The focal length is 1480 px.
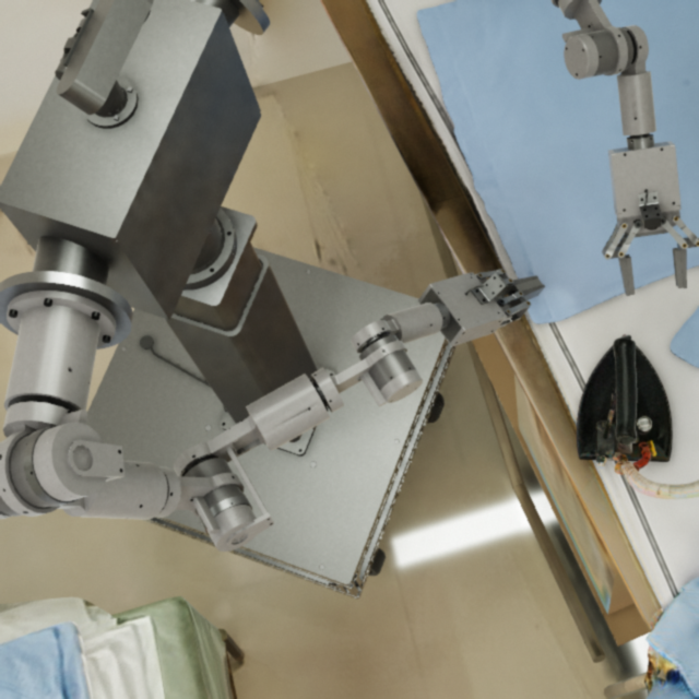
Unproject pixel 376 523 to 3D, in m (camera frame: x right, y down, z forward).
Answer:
(0.050, 0.323, 2.742)

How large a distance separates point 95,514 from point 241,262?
0.526 metres

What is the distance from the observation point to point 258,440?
205.3 centimetres

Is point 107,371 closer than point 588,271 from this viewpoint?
No

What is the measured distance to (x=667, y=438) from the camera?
2.224m

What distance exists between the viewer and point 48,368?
169.1 centimetres

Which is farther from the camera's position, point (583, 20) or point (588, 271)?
point (588, 271)

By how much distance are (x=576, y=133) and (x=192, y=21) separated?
854mm

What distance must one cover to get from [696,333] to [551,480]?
23.73 inches

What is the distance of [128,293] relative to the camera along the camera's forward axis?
189.0cm

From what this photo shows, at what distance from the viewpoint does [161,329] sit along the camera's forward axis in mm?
2904

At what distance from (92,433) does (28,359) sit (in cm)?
12.2

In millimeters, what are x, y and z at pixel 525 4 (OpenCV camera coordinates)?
(301, -588, 2523)

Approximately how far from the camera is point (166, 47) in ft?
5.826

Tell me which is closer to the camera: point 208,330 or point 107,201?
point 107,201

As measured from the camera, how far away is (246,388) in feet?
8.243

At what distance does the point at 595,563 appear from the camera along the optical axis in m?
2.660
